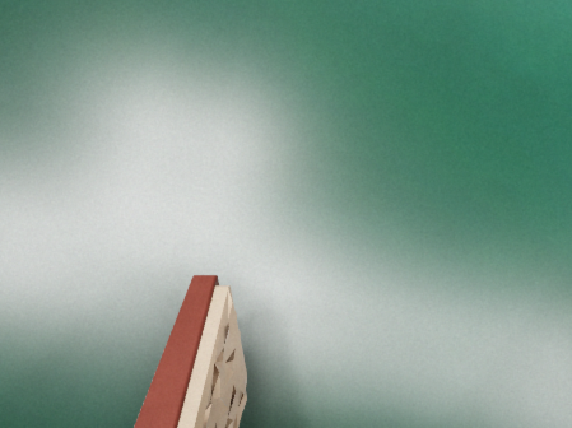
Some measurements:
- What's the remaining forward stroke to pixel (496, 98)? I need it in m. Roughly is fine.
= 0.04
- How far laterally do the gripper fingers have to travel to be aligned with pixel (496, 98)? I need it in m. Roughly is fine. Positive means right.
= +0.01
